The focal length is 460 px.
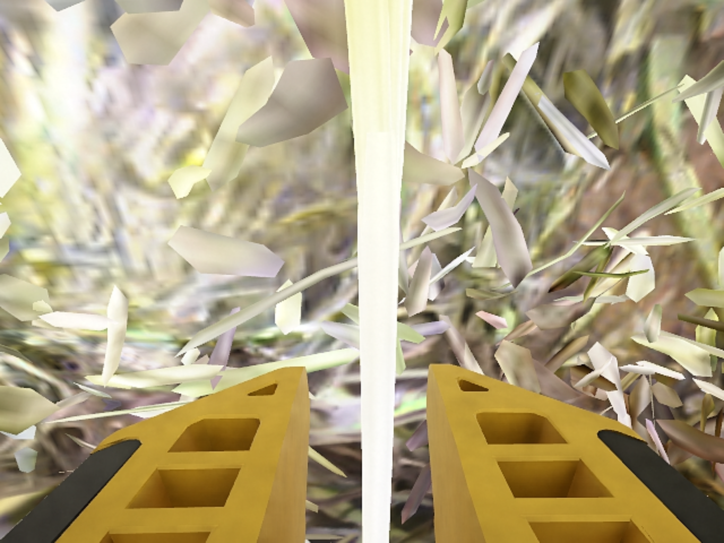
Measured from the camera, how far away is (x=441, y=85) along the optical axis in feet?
0.37

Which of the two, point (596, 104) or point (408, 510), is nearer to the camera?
point (596, 104)

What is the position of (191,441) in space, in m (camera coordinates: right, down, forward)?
(-0.026, 0.026, 0.069)

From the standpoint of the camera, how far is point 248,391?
3.08 inches

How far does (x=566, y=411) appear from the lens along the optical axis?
0.07 meters

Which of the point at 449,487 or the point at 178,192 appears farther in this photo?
the point at 178,192

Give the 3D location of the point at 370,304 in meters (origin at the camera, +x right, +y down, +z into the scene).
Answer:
(0.002, 0.007, 0.093)

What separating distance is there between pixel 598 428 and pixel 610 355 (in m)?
0.15

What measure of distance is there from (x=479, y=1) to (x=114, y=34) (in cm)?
8.6

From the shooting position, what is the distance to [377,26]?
67 millimetres

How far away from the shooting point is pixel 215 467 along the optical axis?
58 millimetres

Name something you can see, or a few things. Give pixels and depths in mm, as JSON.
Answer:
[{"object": "pale plant stalk", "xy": [365, 35], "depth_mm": 67}]

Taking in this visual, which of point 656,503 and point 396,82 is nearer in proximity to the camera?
point 656,503

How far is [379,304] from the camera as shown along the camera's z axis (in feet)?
0.30

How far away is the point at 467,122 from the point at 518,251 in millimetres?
41

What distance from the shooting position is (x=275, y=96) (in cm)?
9.8

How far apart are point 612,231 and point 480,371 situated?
7.6 cm

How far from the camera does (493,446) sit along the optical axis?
0.198 feet
